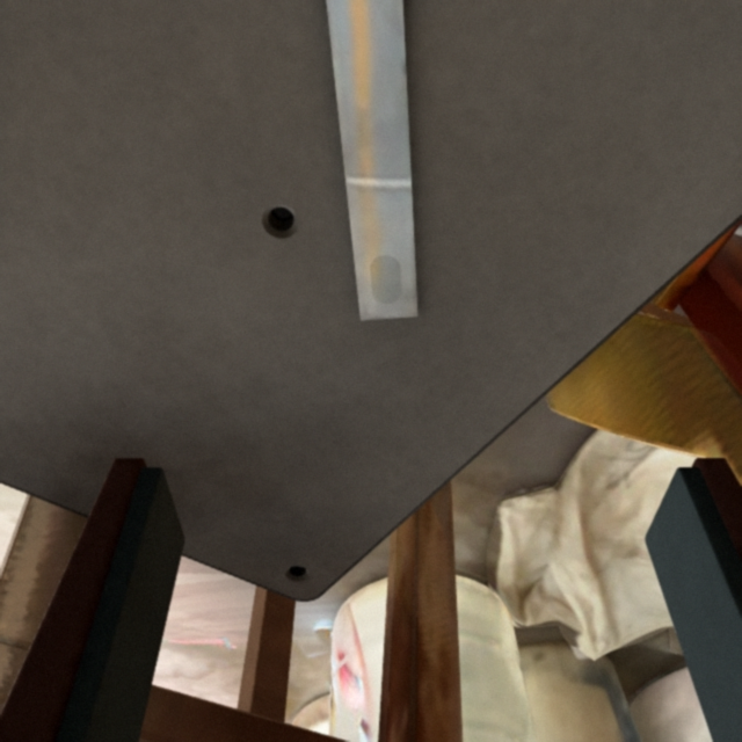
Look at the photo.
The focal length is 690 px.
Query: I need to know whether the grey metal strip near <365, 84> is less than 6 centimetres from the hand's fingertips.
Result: No.
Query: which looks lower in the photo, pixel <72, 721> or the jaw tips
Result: Pixel <72, 721>.
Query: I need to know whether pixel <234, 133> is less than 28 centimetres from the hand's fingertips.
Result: Yes.
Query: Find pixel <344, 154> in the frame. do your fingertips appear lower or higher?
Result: Lower.
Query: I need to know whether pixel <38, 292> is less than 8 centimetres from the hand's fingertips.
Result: No.
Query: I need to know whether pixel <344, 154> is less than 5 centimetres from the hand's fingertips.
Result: No.
